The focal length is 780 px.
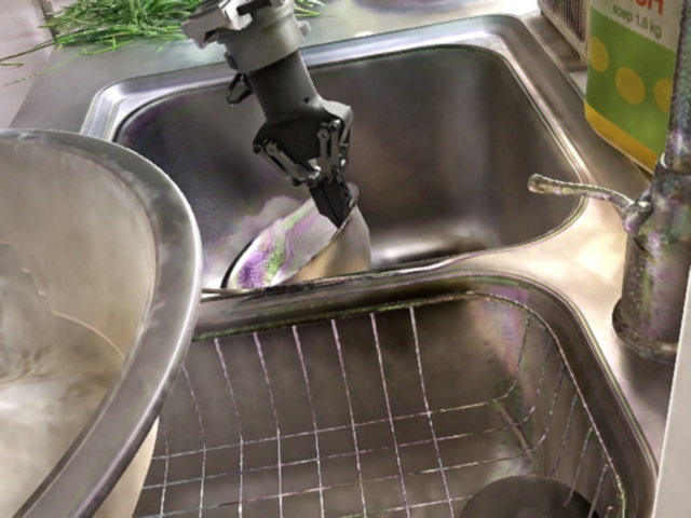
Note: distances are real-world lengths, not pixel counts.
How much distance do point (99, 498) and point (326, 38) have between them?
0.628 metres

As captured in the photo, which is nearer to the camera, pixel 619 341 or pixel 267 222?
pixel 619 341

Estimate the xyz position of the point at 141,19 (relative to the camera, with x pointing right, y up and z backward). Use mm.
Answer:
(-224, 263, -859)

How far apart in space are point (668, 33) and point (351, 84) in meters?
0.367

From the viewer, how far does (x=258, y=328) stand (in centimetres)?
46.2

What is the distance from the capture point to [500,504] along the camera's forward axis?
414mm

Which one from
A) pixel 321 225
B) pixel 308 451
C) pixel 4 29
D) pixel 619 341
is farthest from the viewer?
pixel 4 29

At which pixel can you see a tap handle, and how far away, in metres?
(641,210), 0.357 metres

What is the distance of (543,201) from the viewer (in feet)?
2.015

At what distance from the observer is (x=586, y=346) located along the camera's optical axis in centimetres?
40.8

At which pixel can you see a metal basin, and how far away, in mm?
(112, 261), 387 mm

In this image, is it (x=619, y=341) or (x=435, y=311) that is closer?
(x=619, y=341)

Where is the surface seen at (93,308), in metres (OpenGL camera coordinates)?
(-0.133, -0.026, -0.413)

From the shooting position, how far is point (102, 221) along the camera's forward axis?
0.384m

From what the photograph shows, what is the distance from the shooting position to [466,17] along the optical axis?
2.483ft

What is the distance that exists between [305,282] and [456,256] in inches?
3.73

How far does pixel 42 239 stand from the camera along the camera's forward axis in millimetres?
423

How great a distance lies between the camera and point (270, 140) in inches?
27.10

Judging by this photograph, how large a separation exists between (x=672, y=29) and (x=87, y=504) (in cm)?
38.6

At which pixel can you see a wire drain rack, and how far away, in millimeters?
(607, 468), 353 millimeters
